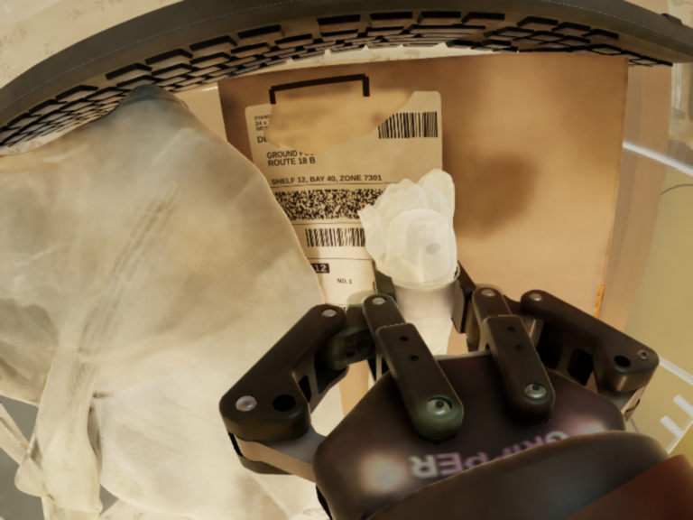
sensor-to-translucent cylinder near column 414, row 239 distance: 140 millimeters
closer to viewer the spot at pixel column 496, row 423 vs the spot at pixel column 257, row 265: the spot at pixel column 496, row 423
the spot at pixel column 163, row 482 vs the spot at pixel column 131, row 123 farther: the spot at pixel column 131, row 123
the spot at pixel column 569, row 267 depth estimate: 175 millimeters
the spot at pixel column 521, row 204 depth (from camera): 170 millimeters
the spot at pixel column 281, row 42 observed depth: 129 millimeters
